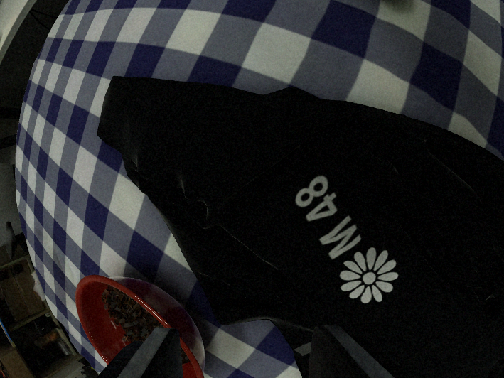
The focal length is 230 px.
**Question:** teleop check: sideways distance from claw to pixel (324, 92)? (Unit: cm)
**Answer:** right by 5.9

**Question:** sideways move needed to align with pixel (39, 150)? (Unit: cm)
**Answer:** left by 31.7

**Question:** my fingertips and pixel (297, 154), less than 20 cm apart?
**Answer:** Yep.

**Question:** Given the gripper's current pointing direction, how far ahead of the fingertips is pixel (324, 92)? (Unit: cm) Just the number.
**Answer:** 7.1

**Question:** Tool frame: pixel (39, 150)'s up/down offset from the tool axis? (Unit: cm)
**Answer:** up by 14.0

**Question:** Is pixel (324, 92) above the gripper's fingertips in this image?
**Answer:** Yep.

